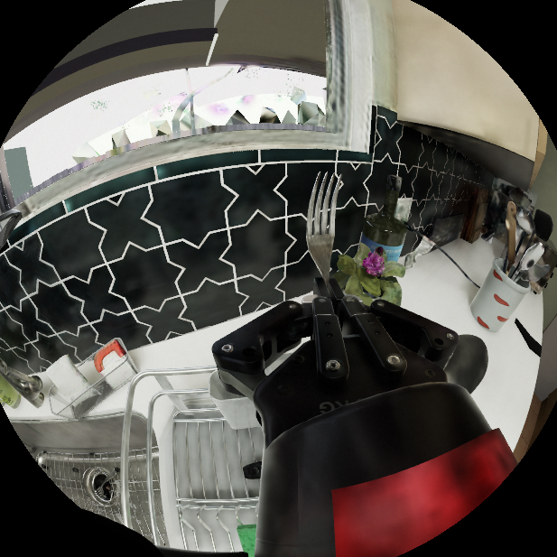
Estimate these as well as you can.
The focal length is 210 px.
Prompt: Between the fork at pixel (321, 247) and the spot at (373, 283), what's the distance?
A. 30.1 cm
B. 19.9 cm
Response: B

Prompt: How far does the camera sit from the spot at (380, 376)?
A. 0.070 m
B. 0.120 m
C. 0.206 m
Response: A

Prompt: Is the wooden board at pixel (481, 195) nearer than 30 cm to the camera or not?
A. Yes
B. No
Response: B

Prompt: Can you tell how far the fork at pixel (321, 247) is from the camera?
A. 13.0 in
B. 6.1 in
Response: B

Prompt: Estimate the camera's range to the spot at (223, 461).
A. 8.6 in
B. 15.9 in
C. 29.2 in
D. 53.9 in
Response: A

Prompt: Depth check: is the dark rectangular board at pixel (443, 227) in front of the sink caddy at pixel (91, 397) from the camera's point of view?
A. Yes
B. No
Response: B

